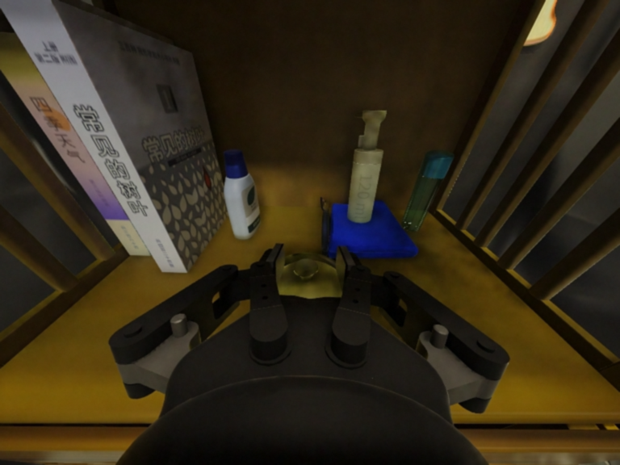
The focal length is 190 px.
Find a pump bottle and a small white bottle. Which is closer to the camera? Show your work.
Pump bottle: pixel (357, 201), depth ≈ 33.3 cm
Small white bottle: pixel (247, 219), depth ≈ 30.0 cm
Compare the depths: 30.0 < 33.3
Closer: small white bottle
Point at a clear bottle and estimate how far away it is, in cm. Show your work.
Location: (423, 187)
Edges: (405, 229), (430, 177)
Apparent span = √((430 - 405)² + (229 - 177)²) = 58 px
True span ≈ 10.2 cm
Distance from the camera = focal length · true span / apparent span = 190 · 10.2 / 58 = 33.4 cm
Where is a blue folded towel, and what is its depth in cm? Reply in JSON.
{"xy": [393, 238], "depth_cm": 29.6}
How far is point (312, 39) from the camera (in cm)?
26.9
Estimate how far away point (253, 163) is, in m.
0.371
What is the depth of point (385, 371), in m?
0.056
